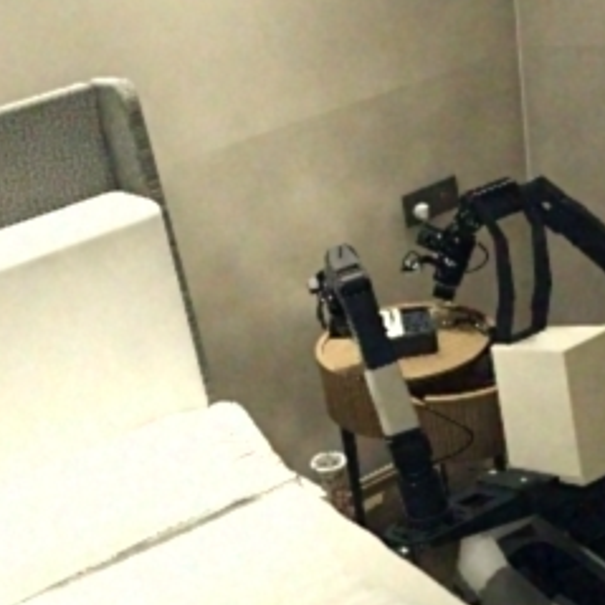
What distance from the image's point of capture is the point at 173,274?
178.5cm

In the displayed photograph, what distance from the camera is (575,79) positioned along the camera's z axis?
237.4cm

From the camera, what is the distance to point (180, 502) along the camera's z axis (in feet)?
5.228

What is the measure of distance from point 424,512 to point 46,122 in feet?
3.390

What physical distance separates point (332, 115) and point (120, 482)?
1.067 metres

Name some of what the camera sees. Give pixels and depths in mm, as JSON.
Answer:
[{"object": "white bedding", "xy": [193, 479], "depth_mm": 1629}]

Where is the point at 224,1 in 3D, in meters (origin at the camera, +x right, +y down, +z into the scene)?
(-0.176, -0.648, 2.005)

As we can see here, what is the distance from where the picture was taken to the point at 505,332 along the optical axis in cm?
178.9

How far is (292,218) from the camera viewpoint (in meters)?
2.223

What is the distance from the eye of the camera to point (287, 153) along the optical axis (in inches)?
85.64

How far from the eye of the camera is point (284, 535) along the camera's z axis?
1523 mm

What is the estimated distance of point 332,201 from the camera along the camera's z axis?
7.467ft

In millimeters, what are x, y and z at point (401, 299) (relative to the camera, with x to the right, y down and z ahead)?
(251, -2, 2465)

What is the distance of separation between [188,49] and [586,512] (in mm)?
1235
